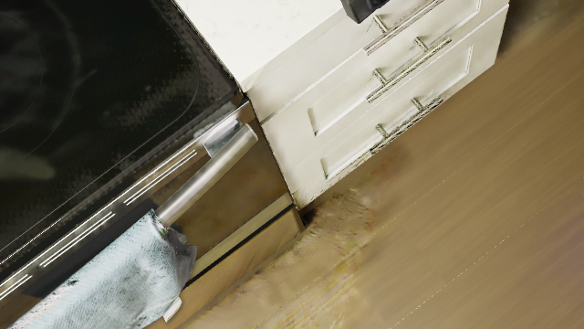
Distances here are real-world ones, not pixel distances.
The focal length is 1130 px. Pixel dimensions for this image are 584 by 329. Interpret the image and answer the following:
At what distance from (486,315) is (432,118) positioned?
1.277 ft

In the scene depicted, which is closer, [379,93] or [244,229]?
[379,93]

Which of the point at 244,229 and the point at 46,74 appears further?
the point at 244,229

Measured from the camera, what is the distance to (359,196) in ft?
7.051

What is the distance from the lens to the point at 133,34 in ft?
4.218

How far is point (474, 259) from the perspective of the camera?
210.0 centimetres

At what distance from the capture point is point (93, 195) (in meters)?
1.245

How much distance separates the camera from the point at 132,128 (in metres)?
1.260

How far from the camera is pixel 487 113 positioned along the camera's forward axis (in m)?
2.165

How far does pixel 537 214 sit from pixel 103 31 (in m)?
1.090

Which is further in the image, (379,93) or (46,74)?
(379,93)

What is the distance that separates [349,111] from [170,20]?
0.476 meters

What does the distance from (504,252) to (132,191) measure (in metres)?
0.991

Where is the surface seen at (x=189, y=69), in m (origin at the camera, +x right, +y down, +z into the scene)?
(-0.116, -0.106, 1.269)

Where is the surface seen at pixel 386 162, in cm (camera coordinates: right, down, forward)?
(18.1, -0.4, 216.0)

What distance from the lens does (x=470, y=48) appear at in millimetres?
1876

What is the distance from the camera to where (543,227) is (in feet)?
6.899
